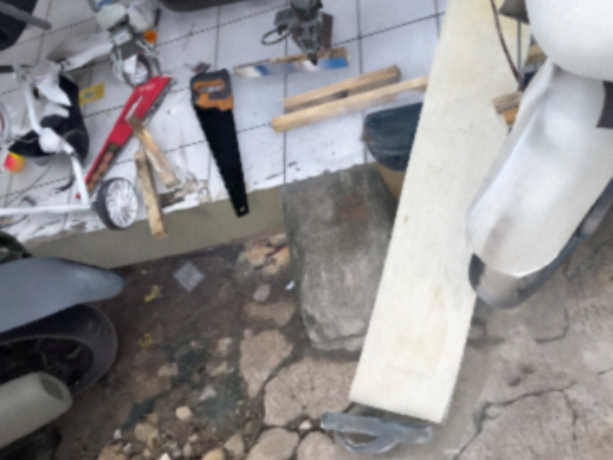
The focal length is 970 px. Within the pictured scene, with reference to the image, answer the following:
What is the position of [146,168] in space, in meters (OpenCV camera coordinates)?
(-0.393, -0.151, 2.400)

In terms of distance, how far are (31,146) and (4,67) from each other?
22.0cm

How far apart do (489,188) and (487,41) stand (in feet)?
1.90

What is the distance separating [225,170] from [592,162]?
978 mm

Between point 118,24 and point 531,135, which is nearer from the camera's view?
point 531,135

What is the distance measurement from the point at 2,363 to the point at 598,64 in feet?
4.67

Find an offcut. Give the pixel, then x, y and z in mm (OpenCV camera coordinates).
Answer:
[162, 170], at (-352, -145, 2375)

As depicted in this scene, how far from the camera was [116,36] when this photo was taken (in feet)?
7.50

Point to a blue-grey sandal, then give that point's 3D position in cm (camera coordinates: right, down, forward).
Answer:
[377, 428], at (13.9, 39.2, 191.7)

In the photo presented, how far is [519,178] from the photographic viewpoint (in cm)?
161.6

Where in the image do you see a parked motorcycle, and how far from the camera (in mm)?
(32, 308), 1942 mm

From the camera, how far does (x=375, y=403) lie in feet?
6.42

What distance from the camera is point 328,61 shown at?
2.28 m

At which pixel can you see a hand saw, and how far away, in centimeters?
(227, 148), 236.2 centimeters

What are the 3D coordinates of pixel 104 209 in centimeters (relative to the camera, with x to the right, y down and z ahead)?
(-46.8, -4.9, 226.0)

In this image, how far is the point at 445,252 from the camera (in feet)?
6.66

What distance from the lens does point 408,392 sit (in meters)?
1.95

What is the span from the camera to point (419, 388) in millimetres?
1947

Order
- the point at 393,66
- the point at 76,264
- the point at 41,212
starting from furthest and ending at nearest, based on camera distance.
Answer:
the point at 41,212 → the point at 393,66 → the point at 76,264

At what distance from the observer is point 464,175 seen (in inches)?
81.46

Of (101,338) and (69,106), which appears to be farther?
(69,106)

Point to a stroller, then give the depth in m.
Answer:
[4,9], 2.177 m
